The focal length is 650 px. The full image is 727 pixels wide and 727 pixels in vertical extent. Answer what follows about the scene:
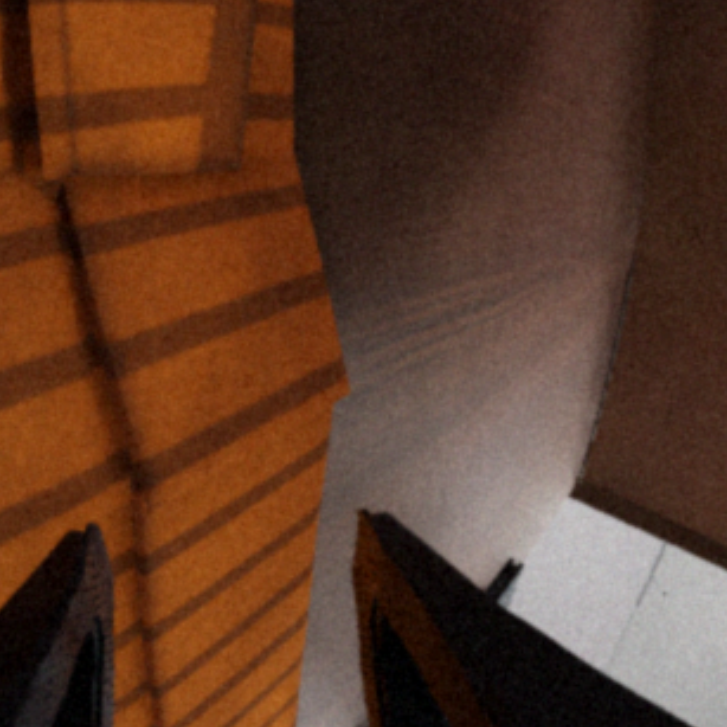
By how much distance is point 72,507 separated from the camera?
4.83 inches

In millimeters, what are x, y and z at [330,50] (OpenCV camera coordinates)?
(-7, -102, 195)

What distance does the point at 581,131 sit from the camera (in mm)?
479

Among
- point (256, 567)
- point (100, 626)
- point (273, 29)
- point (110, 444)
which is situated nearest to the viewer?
point (100, 626)

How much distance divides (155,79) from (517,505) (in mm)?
576

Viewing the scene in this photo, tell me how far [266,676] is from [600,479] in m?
0.824

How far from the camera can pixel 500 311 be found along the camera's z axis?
40.3cm

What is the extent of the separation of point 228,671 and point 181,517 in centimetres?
8.2

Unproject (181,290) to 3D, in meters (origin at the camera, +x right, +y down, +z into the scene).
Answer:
(-0.041, -0.017, 0.143)

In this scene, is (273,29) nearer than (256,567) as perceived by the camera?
Yes

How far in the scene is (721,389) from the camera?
80.8 cm

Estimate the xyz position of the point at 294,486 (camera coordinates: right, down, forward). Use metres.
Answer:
(-0.021, 0.038, 0.195)

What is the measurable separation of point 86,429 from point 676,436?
89.8 cm

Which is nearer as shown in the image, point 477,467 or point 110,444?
point 110,444

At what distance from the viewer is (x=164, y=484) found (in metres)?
0.137

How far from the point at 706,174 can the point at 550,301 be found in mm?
448

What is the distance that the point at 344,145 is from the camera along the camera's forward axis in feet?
0.707

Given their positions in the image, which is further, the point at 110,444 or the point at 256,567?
the point at 256,567

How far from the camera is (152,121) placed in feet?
0.422

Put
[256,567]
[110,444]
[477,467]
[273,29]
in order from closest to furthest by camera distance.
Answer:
[110,444] < [273,29] < [256,567] < [477,467]

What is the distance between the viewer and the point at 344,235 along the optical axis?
0.230 metres

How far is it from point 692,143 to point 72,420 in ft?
2.849

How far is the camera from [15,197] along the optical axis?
0.111 meters
